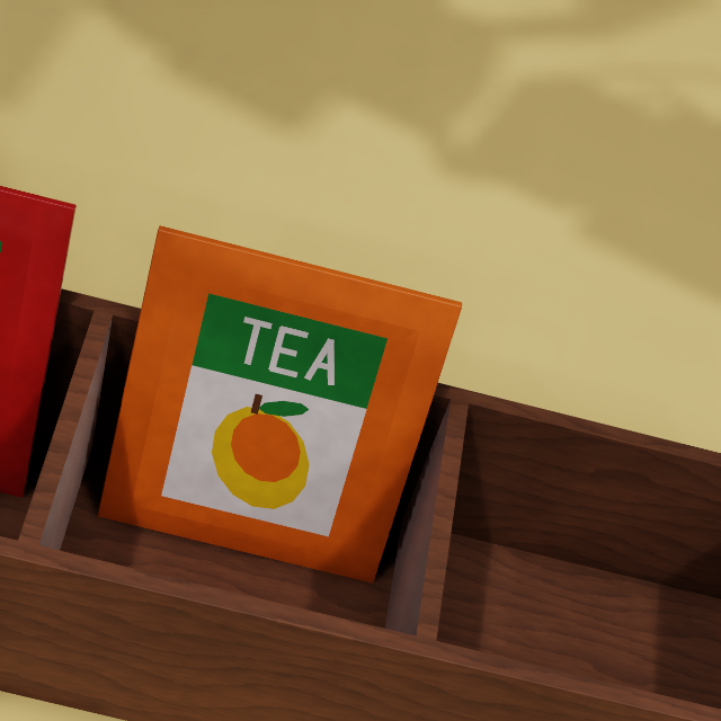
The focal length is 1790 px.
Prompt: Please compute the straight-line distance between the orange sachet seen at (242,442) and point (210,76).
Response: 0.16 m

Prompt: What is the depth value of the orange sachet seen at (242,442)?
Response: 0.39 m

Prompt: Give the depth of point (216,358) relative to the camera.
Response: 0.37 m

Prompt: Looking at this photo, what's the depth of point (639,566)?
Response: 0.42 m

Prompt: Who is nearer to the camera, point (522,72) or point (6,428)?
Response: Point (6,428)

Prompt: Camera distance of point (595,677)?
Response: 0.40 m

